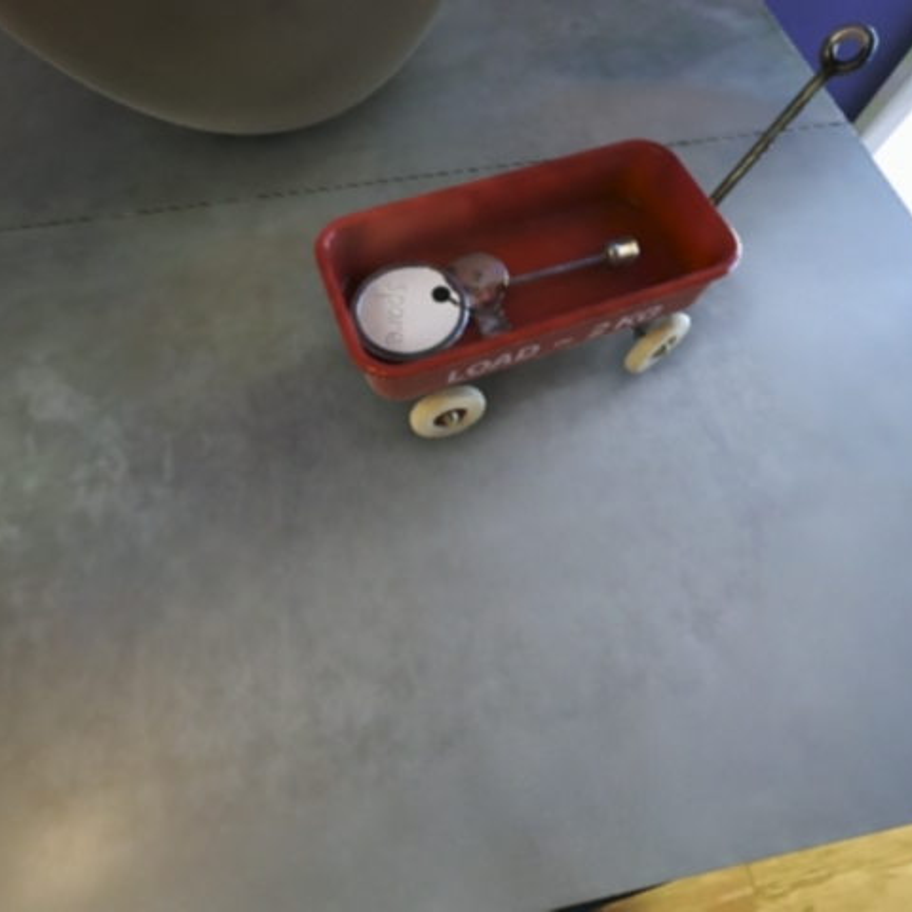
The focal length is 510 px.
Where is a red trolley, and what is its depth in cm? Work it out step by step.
Location: (588, 213)
Opposite edges: (594, 148), (670, 347)
Size in pixels = sqrt((670 - 594)^2 + (347 - 148)^2) = 213 px
Real size: about 5.9 cm
Depth = focal length * real size / size in pixels = 510 * 5.9 / 213 = 14.1 cm
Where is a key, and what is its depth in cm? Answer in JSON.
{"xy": [430, 295], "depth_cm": 13.7}
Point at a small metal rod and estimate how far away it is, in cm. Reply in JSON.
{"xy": [622, 257], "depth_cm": 13.8}
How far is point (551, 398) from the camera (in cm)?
15.7
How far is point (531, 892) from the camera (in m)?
0.111
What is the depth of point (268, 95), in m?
0.156
